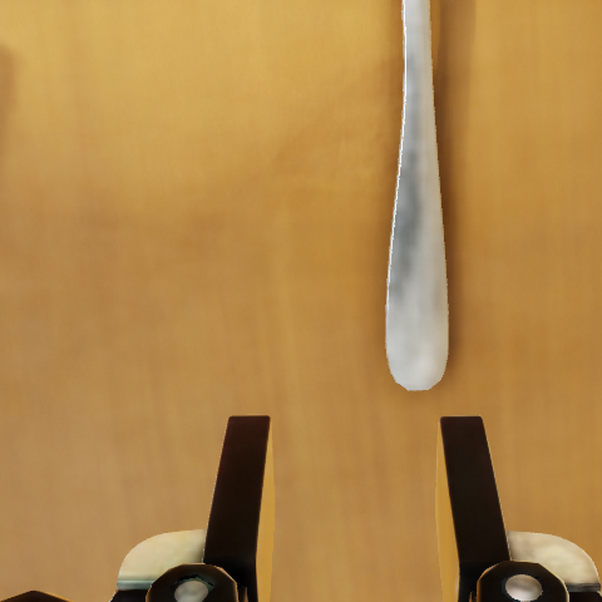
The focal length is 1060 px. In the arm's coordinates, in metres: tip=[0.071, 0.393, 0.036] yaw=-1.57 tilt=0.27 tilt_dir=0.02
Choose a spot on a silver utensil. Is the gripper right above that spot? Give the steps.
Silver utensil: at (415, 276)
Spot straight below the gripper: (354, 339)
Offset right in the image ≈ 0.015 m
Offset up in the image ≈ 0.017 m
Image right, in the arm's axes = (cos(yaw), sin(yaw)) = (cos(-1.57), sin(-1.57)) = (0.001, -1.000)
Image up, in the arm's axes = (-sin(yaw), cos(yaw)) = (1.000, 0.001)
Move = offset right × image right + offset up × image up = 0.015 × (0.001, -1.000) + 0.017 × (1.000, 0.001) = (0.017, -0.015) m
New position = tip + move = (0.071, 0.393) + (0.017, -0.015) = (0.088, 0.378) m
Length of the move = √(0.017² + (-0.015)²) = 0.023 m
Lined up (within 0.02 m)? 0.023 ≥ 0.02, so no
